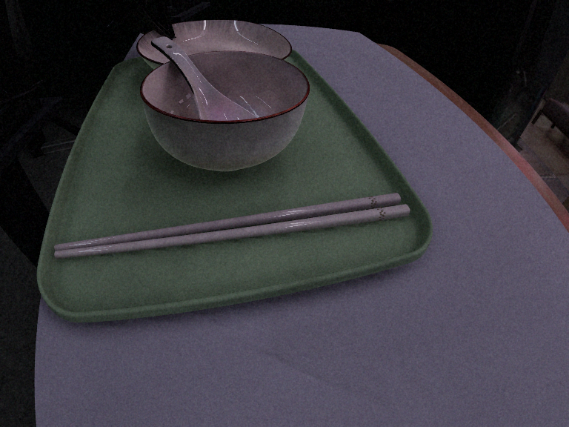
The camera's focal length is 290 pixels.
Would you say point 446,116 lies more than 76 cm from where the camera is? No
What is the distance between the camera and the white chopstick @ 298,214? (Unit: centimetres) 18.7
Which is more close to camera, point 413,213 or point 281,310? point 281,310
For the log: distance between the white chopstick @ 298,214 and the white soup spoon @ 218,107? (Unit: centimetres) 10.6
